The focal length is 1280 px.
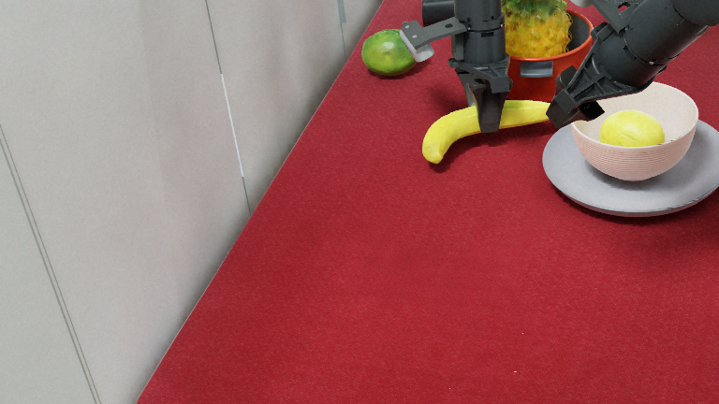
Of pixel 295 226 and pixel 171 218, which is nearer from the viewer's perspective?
pixel 171 218

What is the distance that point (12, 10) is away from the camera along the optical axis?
1.098 metres

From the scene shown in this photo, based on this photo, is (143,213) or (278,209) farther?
(278,209)

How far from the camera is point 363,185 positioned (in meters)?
1.590

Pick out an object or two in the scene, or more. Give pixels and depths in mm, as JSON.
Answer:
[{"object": "yellow banana", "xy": [466, 121], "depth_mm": 1597}]

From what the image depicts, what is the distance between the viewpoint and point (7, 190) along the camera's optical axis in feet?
3.675

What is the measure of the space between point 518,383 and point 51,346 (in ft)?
1.496

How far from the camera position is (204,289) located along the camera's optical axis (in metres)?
1.504

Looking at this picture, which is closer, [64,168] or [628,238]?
[64,168]

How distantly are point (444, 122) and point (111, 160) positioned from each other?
1.566ft

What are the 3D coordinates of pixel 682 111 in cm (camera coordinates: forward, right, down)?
(152.0, 38.3, -10.7)

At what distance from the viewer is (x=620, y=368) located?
1.281 meters

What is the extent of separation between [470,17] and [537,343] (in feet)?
1.410

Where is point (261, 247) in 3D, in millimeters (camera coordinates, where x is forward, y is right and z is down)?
(1512, -115, 53)

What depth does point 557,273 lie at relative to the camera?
141.1cm

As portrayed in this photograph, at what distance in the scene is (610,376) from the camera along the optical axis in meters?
1.274

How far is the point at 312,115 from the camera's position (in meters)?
1.816

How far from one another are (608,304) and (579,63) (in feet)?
1.397
